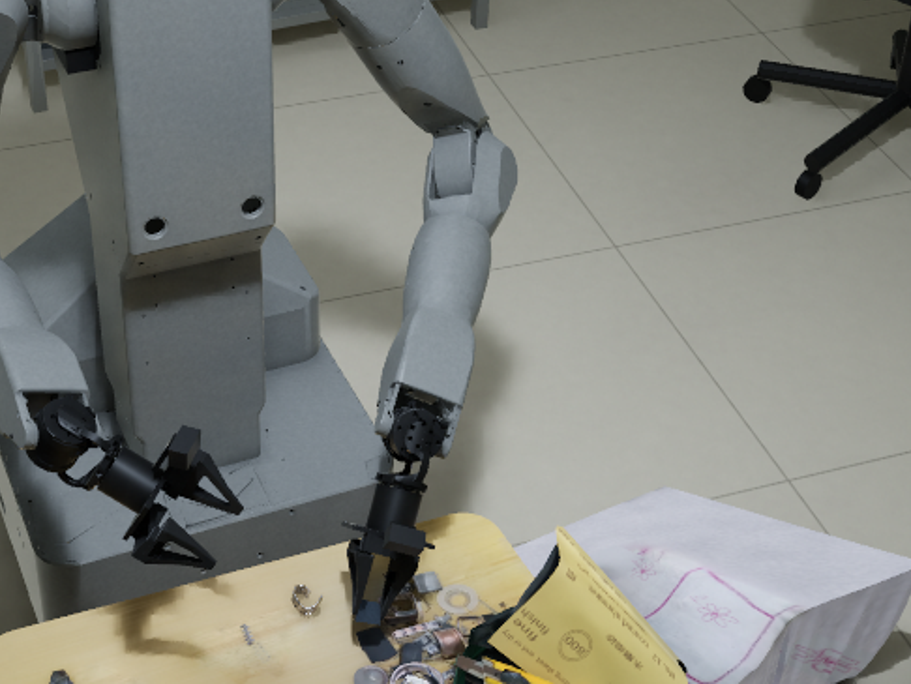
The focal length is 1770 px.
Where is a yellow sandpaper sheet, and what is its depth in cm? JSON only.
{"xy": [585, 636], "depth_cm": 199.7}
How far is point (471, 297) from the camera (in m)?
2.223
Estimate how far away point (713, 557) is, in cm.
236.8
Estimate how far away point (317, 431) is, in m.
2.477
